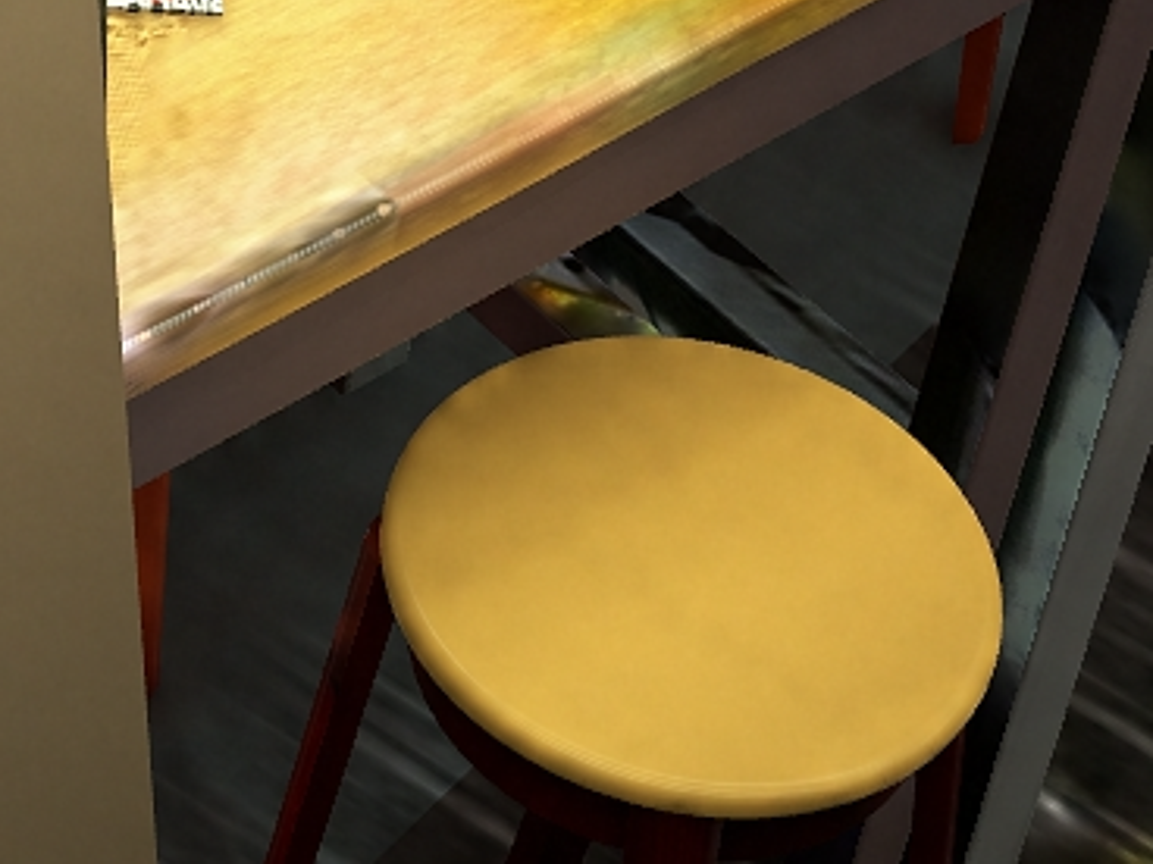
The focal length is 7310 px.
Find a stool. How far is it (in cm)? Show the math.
Location: (734, 652)
Edges: (344, 599), (1001, 599)
Span in the image = 1001 - 344 = 657 px
Real span ~ 32.7 cm
Distance from the camera = focal length * real span / span in the image = 7310 * 32.7 / 657 = 363.8 cm
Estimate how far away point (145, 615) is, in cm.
435.1
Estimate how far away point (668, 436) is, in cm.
370.6
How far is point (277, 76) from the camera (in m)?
3.42
